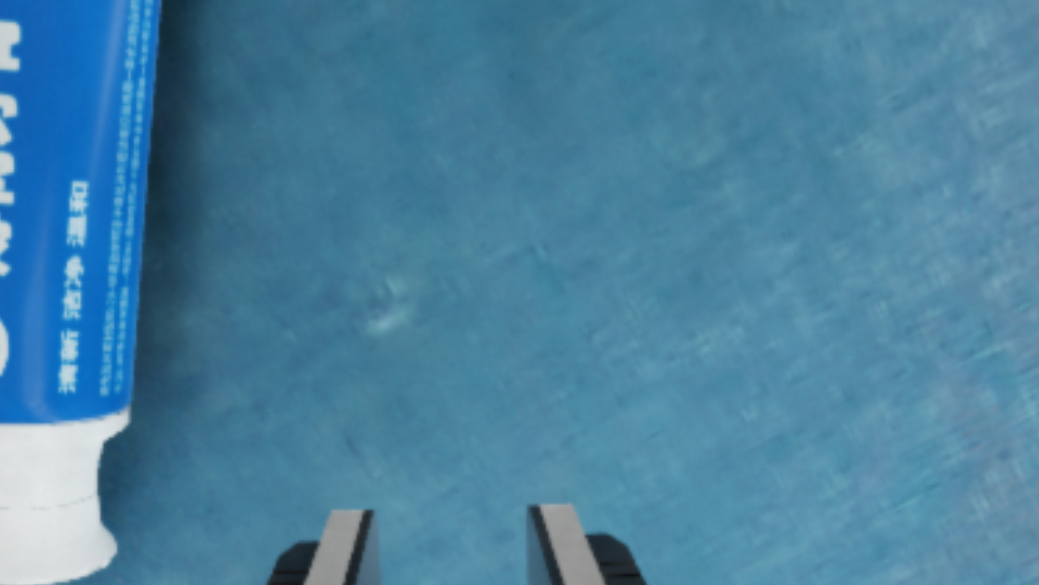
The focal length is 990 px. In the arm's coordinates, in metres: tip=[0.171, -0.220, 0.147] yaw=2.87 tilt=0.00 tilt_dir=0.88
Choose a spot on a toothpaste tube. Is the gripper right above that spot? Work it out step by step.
Toothpaste tube: at (76, 15)
Spot straight below the gripper: (451, 448)
Gap right in the picture ≈ -0.062 m
Gap up in the picture ≈ 0.090 m
Picture right, in the arm's axes = (cos(yaw), sin(yaw)) = (cos(2.87), sin(2.87)) = (-0.963, 0.268)
Picture up, in the arm's axes = (-sin(yaw), cos(yaw)) = (-0.268, -0.963)
Move = gap right * picture right + gap up * picture up = -0.062 * (-0.963, 0.268) + 0.090 * (-0.268, -0.963) = (0.036, -0.103) m
Goal = tip + move = (0.171, -0.220) + (0.036, -0.103) = (0.207, -0.323) m
Length of the move = sqrt(0.036^2 + (-0.103)^2) = 0.109 m
Lined up (within 0.02 m)? 0.109 >= 0.02, so no
